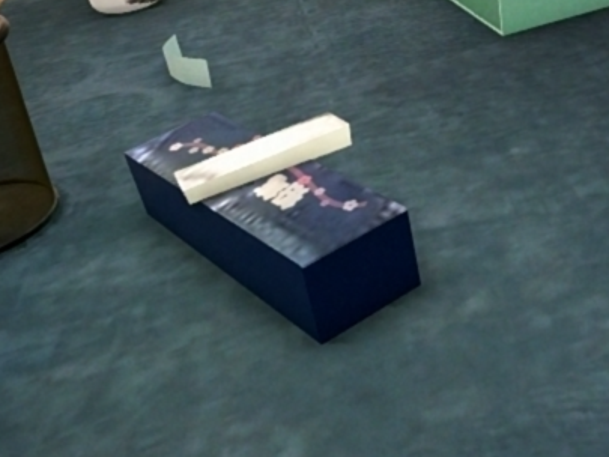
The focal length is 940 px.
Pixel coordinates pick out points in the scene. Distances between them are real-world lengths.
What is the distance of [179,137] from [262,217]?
3.99 inches

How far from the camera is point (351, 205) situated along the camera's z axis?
1.229 feet

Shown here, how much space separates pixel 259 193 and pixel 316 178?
2.5 centimetres

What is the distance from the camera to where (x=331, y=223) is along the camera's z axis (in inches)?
14.40

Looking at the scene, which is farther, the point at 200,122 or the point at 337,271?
the point at 200,122

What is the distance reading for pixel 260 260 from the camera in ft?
1.227

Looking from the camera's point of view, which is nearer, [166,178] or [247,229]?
[247,229]

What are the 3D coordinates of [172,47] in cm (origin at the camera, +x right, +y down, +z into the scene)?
(-9.0, -12.3, 65.4)

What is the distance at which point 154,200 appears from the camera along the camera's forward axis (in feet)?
1.500

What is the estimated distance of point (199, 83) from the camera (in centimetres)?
61.5

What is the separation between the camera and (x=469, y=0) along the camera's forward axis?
0.628 m

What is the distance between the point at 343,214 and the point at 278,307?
0.154 ft

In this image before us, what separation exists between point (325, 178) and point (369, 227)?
0.159 feet

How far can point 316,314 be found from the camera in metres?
0.354

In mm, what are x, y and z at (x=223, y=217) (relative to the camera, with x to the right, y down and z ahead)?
(-33, -5, 387)

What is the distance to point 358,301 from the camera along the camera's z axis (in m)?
0.364

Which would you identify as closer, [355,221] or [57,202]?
[355,221]
